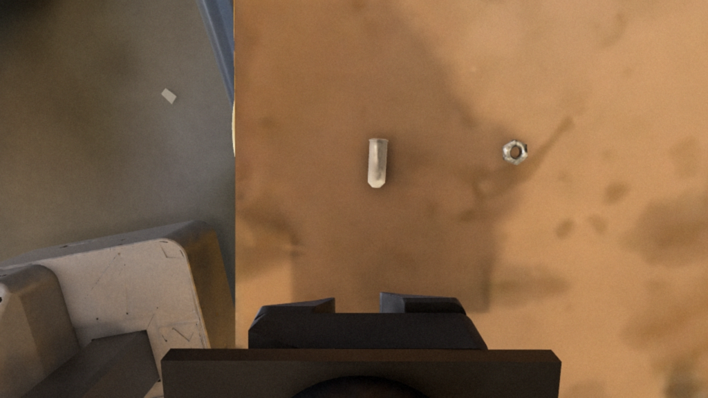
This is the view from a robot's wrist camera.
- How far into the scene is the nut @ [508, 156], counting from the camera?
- 21.8 cm
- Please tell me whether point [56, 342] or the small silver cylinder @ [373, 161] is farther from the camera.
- point [56, 342]
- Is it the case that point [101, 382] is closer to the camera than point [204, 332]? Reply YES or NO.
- YES
